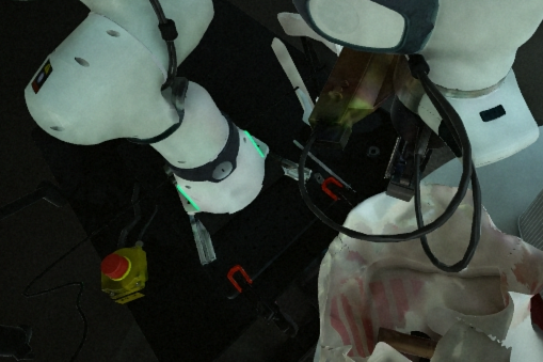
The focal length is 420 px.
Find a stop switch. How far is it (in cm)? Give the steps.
Location: (134, 276)
Edge pixels: (119, 248), (138, 298)
Apparent size = √((138 − 119)² + (298 − 248)²) = 53 px
Actual size ≈ 9.4 cm
Depth = focal length × actual size / apparent size = 420 × 9.4 / 53 = 74.5 cm
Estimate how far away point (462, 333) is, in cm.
41.9
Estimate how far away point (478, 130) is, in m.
0.322
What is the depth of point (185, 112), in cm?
55.1
